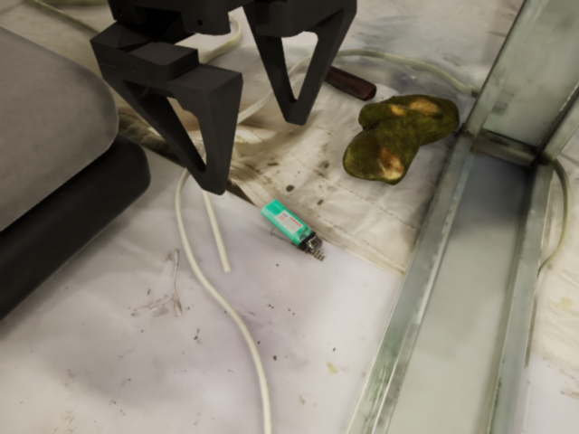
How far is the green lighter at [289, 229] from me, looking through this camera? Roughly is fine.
The distance between the lens and the green lighter at [289, 229] is 50 cm.
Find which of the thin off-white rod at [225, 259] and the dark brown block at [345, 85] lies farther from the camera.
Depth comparison of the thin off-white rod at [225, 259] and the dark brown block at [345, 85]: the farther is the dark brown block.
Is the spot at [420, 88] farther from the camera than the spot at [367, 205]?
yes
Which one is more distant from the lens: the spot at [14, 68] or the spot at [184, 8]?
Of the pair the spot at [14, 68] and the spot at [184, 8], the one farther out is the spot at [14, 68].
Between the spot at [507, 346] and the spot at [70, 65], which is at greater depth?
As for the spot at [507, 346] and the spot at [70, 65], the farther away is the spot at [507, 346].
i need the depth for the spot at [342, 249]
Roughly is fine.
From where the picture was taken, the spot at [342, 249] is about 50 cm away.
